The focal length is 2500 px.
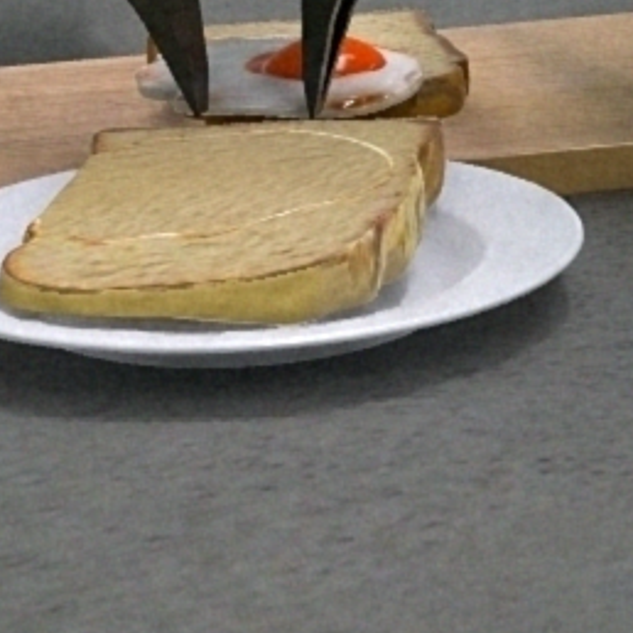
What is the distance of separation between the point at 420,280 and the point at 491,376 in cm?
8.0

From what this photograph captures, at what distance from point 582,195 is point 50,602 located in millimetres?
359

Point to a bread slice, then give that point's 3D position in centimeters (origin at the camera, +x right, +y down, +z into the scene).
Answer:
(246, 251), at (-1.9, -1.8, 68.7)

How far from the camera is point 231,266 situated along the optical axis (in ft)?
2.222

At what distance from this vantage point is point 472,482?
1.947ft

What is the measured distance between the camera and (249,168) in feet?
2.478

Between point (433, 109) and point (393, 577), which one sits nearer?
point (393, 577)

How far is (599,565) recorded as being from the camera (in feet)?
1.777

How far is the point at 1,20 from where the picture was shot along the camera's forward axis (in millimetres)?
1234

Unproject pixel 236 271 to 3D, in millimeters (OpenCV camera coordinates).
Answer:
(-22, -12, 674)

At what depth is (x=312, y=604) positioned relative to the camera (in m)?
0.529

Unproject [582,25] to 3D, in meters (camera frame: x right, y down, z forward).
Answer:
(0.111, -0.121, 1.047)

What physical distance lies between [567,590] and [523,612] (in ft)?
0.048

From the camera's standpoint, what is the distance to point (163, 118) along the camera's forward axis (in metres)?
0.916

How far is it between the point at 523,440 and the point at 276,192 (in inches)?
5.72

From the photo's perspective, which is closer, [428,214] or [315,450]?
[315,450]

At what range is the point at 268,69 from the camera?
0.869 m
